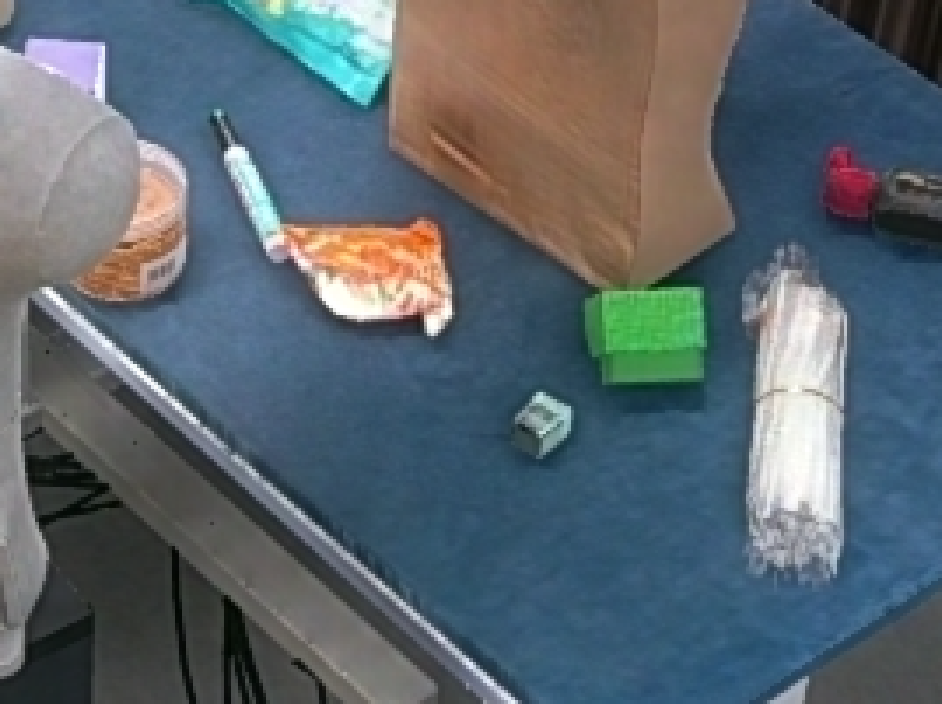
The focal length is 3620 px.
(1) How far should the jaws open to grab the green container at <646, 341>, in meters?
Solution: Just about 0.07 m.
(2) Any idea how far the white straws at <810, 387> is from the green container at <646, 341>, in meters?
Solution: About 0.10 m.
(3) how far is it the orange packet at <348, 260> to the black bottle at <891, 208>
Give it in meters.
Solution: Somewhere around 0.35 m.
